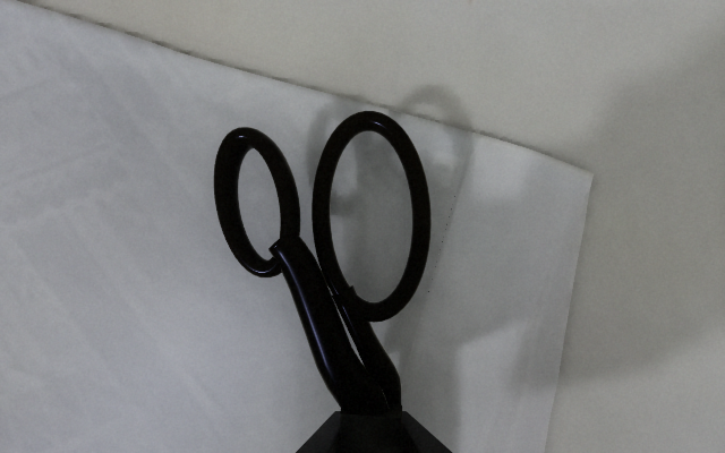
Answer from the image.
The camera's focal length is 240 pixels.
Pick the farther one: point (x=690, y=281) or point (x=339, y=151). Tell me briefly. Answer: It would be point (x=690, y=281).
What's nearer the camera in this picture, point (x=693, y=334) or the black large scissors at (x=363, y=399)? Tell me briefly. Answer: Closer: the black large scissors at (x=363, y=399)
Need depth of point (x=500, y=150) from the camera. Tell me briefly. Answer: It's 5.5 inches away.
